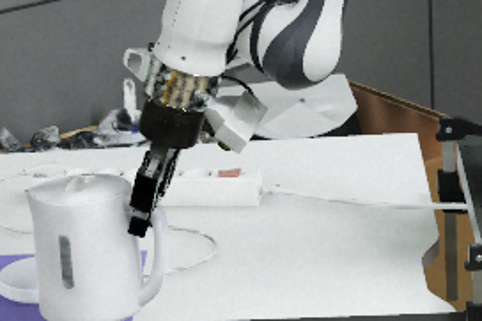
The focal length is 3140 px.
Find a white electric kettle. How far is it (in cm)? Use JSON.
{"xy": [84, 277], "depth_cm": 379.4}
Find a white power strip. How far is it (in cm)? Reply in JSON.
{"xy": [195, 194], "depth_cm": 437.7}
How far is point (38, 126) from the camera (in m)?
5.472
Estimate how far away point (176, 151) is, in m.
3.795
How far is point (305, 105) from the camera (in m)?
5.305
